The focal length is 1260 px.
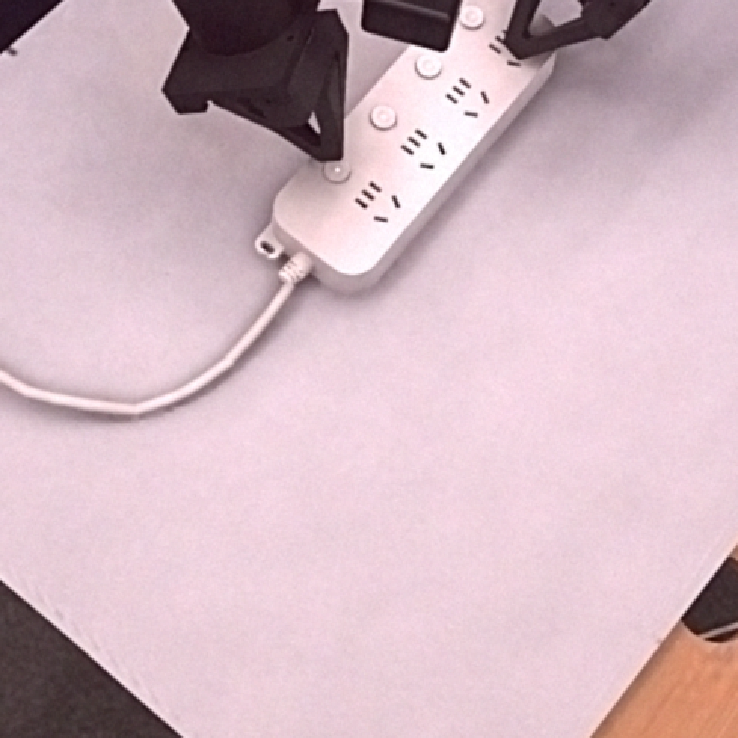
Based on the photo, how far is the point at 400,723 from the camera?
662 mm

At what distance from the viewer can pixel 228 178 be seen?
0.736 meters

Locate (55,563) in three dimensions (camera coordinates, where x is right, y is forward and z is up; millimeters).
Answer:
(-162, 675, -102)

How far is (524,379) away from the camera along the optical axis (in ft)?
2.343

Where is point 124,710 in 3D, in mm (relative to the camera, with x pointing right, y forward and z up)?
(-245, 1301, -346)

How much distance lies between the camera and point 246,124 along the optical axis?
0.746 metres

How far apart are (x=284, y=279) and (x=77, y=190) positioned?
0.129 meters

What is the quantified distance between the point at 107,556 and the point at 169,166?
0.223 metres

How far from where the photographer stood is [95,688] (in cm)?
130.5

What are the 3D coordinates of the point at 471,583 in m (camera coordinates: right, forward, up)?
(0.056, 0.682, -0.117)

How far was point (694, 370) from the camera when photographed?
2.363ft

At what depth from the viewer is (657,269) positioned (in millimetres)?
736

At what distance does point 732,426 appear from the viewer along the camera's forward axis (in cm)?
71.3

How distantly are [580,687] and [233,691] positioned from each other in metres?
0.184

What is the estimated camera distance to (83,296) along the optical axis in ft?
2.340
